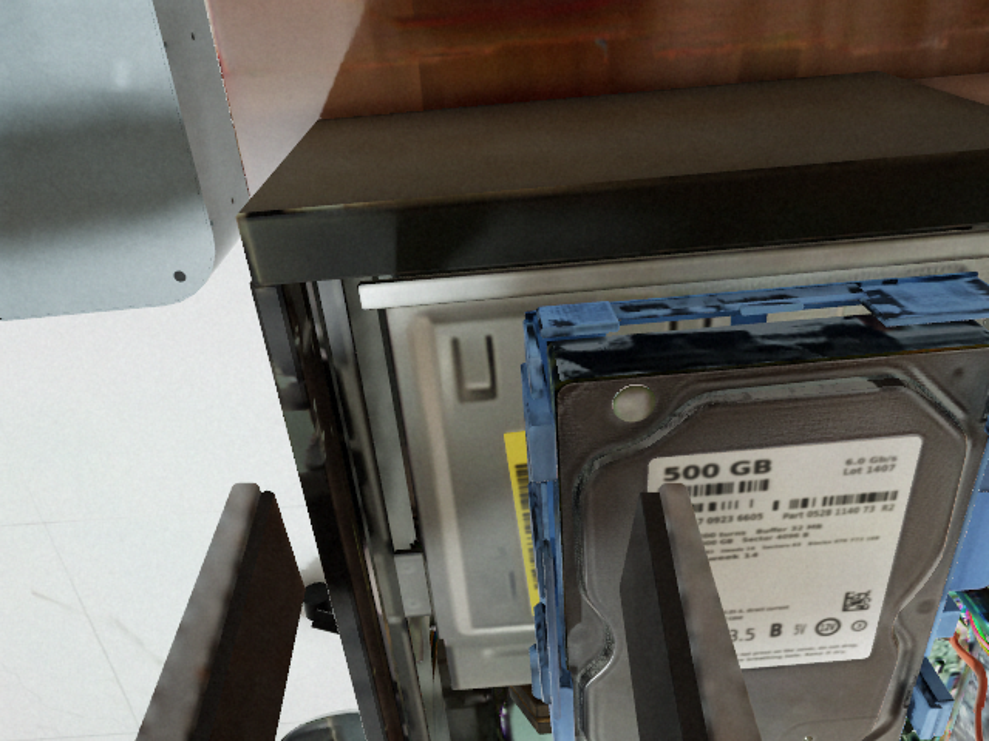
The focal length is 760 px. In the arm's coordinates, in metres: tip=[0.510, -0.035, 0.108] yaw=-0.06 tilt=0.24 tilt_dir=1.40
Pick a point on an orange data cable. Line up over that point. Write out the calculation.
Orange data cable: at (963, 656)
Going straight down, the gripper lands at: (464, 335)
Error right in the image ≈ 0.207 m
Error up in the image ≈ -0.177 m
Image right, in the arm's axes = (cos(yaw), sin(yaw)) = (cos(-0.06), sin(-0.06)) = (0.998, -0.060)
Image up, in the arm's axes = (-sin(yaw), cos(yaw)) = (0.060, 0.998)
Move = error right × image right + error up × image up = 0.207 × (0.998, -0.060) + (-0.177) × (0.060, 0.998) = (0.196, -0.189) m
New position = tip + move = (0.510, -0.035) + (0.196, -0.189) = (0.706, -0.224) m
Distance to move = √(0.196² + (-0.189)²) = 0.272 m
Lined up to begin with (within 0.02 m)? 0.272 ≥ 0.02, so no
